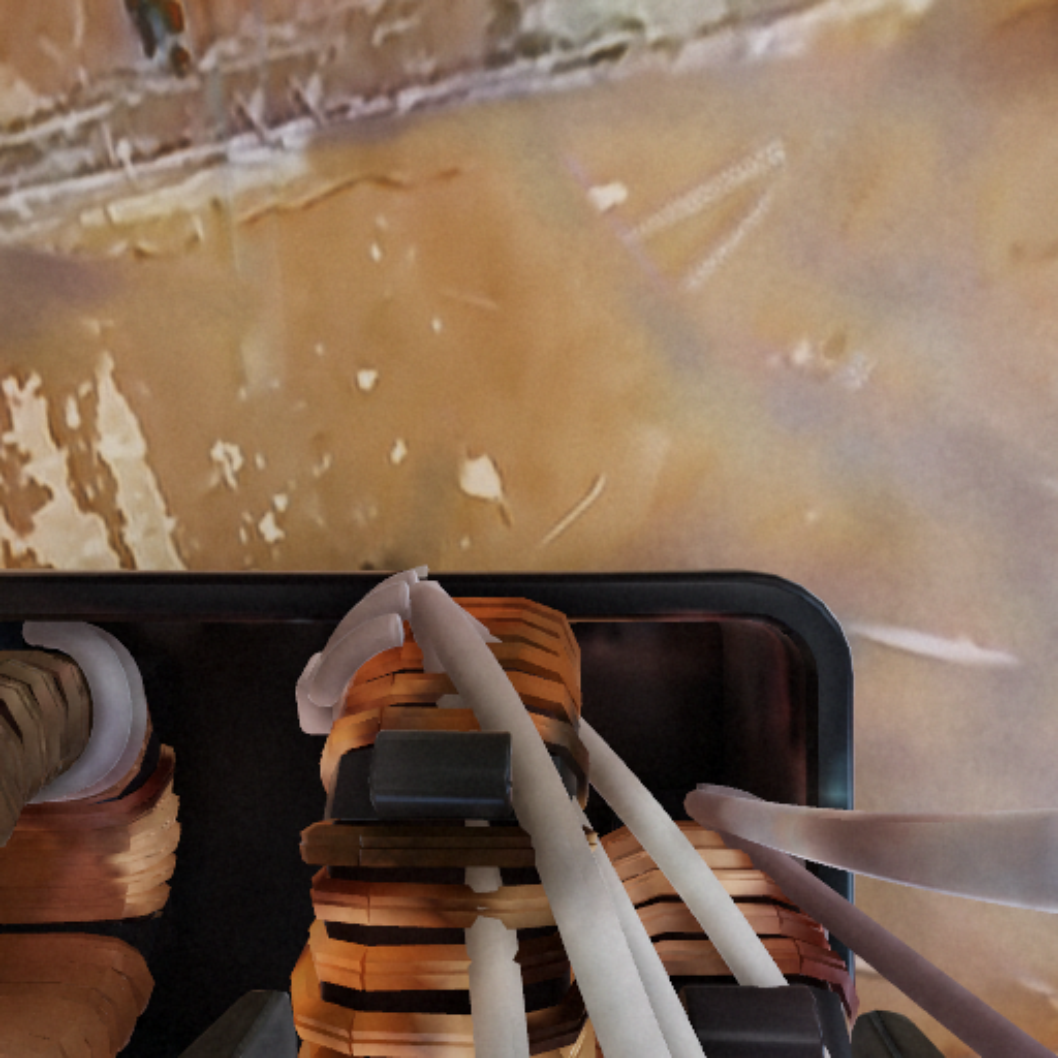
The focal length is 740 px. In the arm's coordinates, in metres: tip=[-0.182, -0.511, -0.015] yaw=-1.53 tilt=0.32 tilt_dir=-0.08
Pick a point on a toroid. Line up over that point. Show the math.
Toroid: pixel (453, 864)
Where the gripper would land: (561, 934)
Offset right in the image ~ -0.016 m
Offset up in the image ~ 0.010 m
Image right, in the arm's axes = (cos(yaw), sin(yaw)) = (cos(-1.53), sin(-1.53)) = (0.041, -0.999)
Image up, in the arm's axes = (-sin(yaw), cos(yaw)) = (0.999, 0.041)
Move = offset right * image right + offset up * image up = -0.016 * (0.041, -0.999) + 0.010 * (0.999, 0.041) = (0.009, 0.016) m
New position = tip + move = (-0.182, -0.511) + (0.009, 0.016) = (-0.173, -0.495) m
Length of the move = sqrt(0.009**2 + 0.016**2) = 0.018 m
Already lined up (within 0.02 m)? 0.018 < 0.02, so yes
